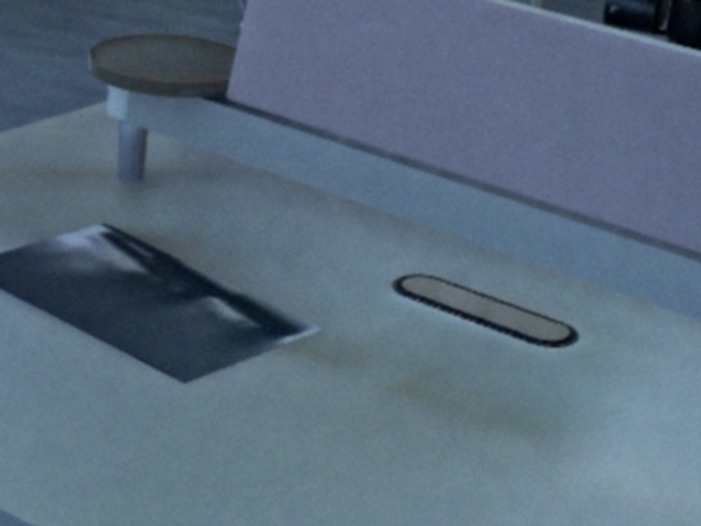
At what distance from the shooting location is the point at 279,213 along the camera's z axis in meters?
2.091

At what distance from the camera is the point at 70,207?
2.046 m

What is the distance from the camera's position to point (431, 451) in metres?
1.598

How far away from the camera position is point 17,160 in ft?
7.111

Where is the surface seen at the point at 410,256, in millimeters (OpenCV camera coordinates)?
(66, -7, 2009)

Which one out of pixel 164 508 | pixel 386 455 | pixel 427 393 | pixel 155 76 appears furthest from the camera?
pixel 155 76

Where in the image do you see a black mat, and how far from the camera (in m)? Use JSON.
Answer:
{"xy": [183, 301], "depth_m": 1.831}

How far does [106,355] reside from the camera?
1.710 m

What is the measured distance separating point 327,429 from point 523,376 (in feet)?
0.769

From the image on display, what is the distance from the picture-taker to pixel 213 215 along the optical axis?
6.779 ft

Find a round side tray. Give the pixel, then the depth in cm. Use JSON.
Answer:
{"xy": [183, 66], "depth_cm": 203.0}

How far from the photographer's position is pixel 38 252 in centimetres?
190.0

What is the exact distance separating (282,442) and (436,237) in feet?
1.764

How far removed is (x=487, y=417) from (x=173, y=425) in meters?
0.289

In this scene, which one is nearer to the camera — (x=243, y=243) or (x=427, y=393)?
(x=427, y=393)

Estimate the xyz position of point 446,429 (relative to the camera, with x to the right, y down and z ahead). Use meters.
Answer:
(0.086, 0.149, 1.640)

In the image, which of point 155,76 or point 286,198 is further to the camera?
point 286,198

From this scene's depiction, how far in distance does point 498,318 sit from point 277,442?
1.215 ft

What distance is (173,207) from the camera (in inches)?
81.73
